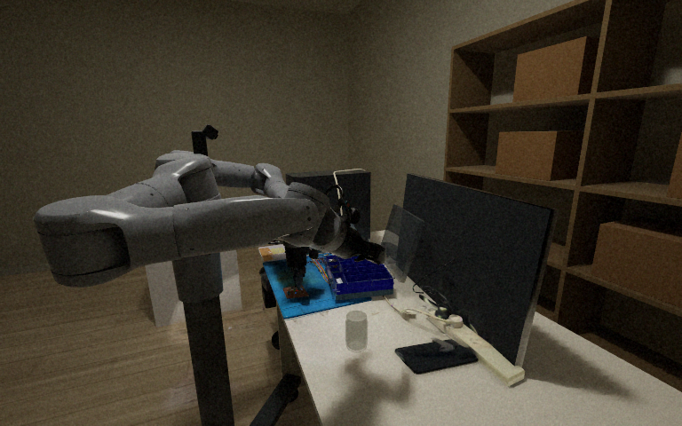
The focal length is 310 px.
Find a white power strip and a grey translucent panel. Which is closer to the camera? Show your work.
White power strip: at (492, 356), depth ≈ 74.0 cm
Grey translucent panel: at (376, 284), depth ≈ 102.9 cm
Compare the depths: 74.0 < 102.9
Answer: white power strip
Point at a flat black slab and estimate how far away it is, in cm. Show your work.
Pixel: (440, 352)
Opposite edges: (402, 361), (465, 347)
Size in the image = √((465 − 402)² + (361 − 347)²) = 65 px
True size ≈ 16.2 cm
Distance from the camera = focal length × true size / size in the image = 310 × 16.2 / 65 = 77.3 cm
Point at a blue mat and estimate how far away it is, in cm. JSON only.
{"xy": [275, 277], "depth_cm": 121.1}
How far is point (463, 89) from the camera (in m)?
1.879
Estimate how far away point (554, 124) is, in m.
1.624
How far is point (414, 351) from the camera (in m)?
0.780
